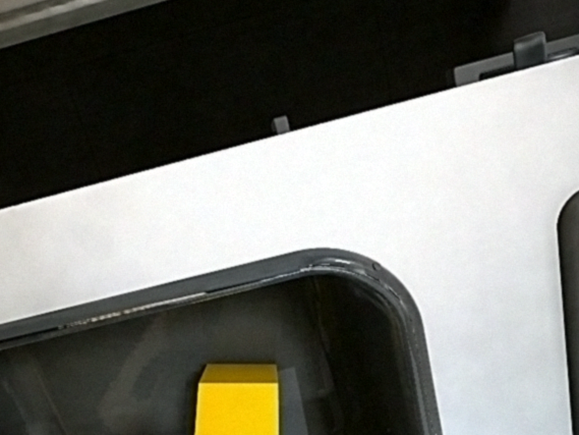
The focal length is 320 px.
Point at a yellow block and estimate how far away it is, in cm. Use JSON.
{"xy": [247, 389], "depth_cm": 16.3}
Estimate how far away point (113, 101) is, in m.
0.63
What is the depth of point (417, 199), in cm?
10.9
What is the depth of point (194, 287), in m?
0.11
